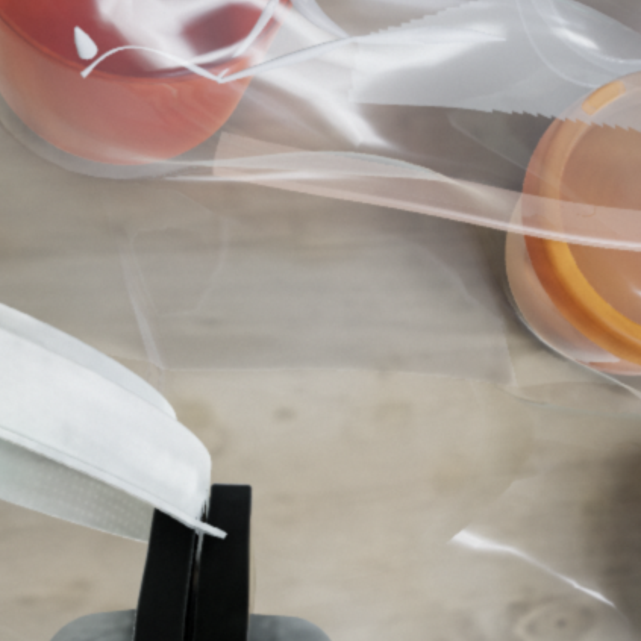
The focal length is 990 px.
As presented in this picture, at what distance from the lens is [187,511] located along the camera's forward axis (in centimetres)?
13.9

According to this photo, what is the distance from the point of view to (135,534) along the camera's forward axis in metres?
0.184

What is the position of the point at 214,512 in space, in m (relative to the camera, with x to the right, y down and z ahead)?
(-0.016, 0.028, 0.145)

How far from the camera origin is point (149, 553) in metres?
0.137

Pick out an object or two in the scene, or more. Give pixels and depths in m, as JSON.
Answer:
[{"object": "orange container", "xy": [572, 287], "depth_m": 0.236}]

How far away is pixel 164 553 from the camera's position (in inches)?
5.37

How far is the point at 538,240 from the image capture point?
0.784 feet

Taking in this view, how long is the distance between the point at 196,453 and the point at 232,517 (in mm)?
11

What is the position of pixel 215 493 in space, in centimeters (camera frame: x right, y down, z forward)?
(-1.6, 2.6, 14.9)

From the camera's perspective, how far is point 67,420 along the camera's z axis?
0.397ft

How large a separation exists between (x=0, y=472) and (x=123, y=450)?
81 mm

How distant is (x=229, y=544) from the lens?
0.457 ft

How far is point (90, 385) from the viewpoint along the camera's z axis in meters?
0.125
